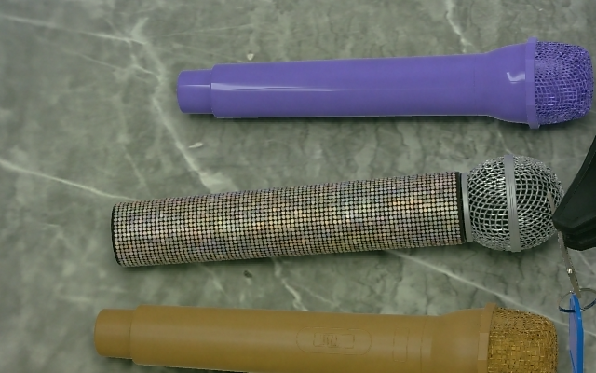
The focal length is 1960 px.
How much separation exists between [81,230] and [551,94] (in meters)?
0.270

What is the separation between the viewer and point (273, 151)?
1.113m

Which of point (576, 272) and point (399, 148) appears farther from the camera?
point (399, 148)

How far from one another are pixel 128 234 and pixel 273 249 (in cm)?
7.7

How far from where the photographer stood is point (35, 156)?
44.54 inches

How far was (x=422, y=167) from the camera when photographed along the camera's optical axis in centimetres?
109.2

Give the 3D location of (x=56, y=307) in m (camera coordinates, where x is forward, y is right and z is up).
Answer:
(1.050, -0.129, -0.065)

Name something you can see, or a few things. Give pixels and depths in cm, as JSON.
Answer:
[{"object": "purple microphone", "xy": [475, 85], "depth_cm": 108.1}, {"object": "metal keyring attachment", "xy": [562, 244], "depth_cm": 82.6}, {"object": "blue keyring tag", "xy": [579, 331], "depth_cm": 84.2}, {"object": "glittery microphone", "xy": [485, 195], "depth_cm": 101.0}]

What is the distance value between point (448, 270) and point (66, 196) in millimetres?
225

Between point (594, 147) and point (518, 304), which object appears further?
point (518, 304)

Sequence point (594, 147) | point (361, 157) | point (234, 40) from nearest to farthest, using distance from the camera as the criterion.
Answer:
point (594, 147)
point (361, 157)
point (234, 40)

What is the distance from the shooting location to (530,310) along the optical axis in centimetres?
101.3

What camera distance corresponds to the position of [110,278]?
1060mm

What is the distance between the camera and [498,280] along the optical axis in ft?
3.375

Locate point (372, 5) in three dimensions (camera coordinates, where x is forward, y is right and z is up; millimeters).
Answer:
(1191, 45, 110)

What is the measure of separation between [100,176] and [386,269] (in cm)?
18.2

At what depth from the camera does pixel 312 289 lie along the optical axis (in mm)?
1039

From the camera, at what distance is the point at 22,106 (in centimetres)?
116.1
